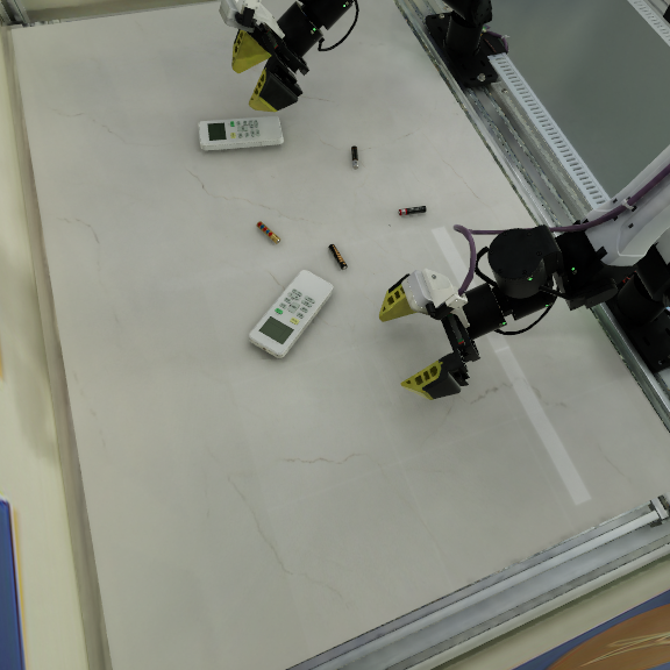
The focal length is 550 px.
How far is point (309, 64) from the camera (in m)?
1.003
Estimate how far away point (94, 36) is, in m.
0.979
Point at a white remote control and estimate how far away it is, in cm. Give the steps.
Pixel: (240, 136)
Opposite edges: (199, 136), (281, 129)
Span in the image = sqrt((281 - 199)^2 + (136 - 129)^2) = 82 px
Actual span ≈ 13.0 cm
Distance from the camera = focal length * actual span / span in the image = 550 * 13.0 / 82 = 87.2 cm
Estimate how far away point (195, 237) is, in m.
0.800
